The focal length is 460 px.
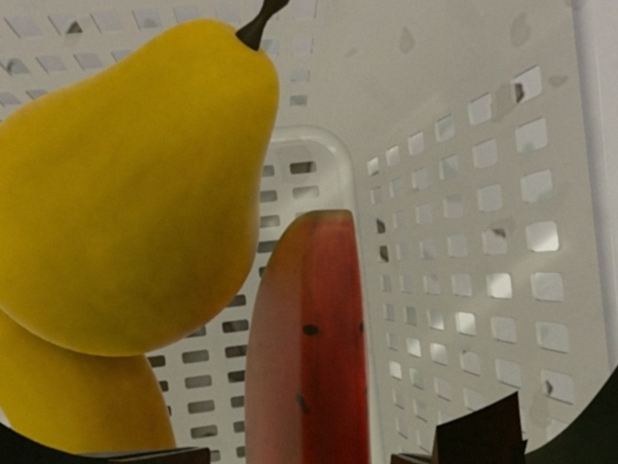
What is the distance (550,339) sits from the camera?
7.46 inches

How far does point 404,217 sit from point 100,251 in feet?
0.41

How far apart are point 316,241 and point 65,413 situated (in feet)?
0.29

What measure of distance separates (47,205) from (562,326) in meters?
0.19

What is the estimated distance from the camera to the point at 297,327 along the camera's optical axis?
0.378 ft

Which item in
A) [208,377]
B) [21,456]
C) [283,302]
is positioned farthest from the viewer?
[208,377]

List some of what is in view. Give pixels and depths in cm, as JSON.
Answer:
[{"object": "red watermelon slice", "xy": [303, 416], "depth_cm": 11.1}, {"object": "yellow pear", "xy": [110, 190], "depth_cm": 9.5}]

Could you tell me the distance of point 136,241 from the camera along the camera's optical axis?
9.8 centimetres

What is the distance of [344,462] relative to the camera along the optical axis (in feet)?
0.36

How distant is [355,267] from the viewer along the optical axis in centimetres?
11.2

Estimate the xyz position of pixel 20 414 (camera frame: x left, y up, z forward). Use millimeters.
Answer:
(82, -52, 129)

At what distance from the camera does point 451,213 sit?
0.621 ft

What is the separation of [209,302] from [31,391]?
2.36 inches

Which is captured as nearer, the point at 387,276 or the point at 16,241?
the point at 16,241

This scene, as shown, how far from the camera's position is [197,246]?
0.11 m

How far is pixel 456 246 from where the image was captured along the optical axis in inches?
7.43

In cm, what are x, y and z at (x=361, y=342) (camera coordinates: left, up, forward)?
(-1.3, -2.7, 11.2)
